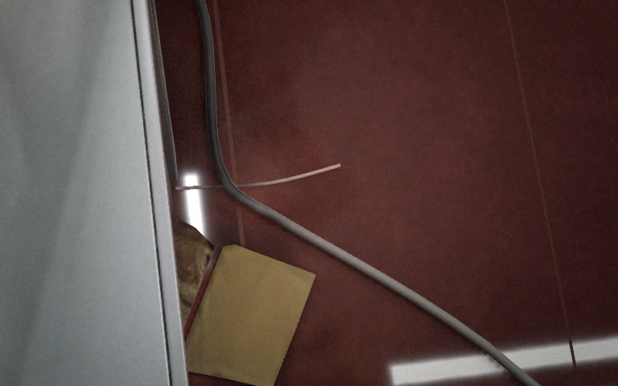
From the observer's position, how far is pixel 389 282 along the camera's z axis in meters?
1.421

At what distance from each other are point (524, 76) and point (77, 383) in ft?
3.293

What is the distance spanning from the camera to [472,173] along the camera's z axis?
1482mm

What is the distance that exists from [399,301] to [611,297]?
282 mm

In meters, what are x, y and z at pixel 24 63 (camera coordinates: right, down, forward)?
(-0.184, -0.084, 0.715)

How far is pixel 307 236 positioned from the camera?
1429mm

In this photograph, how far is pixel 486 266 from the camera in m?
1.449

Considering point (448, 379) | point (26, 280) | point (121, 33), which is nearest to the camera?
point (26, 280)

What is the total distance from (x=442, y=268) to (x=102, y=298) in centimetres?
82.4

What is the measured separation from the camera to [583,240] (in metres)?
1.469

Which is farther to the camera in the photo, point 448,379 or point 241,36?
point 241,36

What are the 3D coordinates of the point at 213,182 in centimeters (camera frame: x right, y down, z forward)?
(-12.6, -1.3, 145.2)

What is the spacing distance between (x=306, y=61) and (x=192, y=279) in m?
0.339

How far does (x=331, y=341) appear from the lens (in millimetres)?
1408

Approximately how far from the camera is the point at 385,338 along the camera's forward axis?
141.4 centimetres

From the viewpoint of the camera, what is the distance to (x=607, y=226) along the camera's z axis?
147.6 centimetres

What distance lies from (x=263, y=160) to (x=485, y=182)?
0.299 metres

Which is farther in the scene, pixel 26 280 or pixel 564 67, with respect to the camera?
pixel 564 67

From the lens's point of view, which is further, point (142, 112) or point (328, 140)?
point (328, 140)

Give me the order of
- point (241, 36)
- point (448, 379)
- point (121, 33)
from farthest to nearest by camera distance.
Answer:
point (241, 36)
point (448, 379)
point (121, 33)

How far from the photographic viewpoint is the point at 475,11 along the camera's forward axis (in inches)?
60.83

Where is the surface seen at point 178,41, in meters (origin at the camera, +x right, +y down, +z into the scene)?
(-0.178, -0.207, 1.501)

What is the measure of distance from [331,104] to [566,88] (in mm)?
328
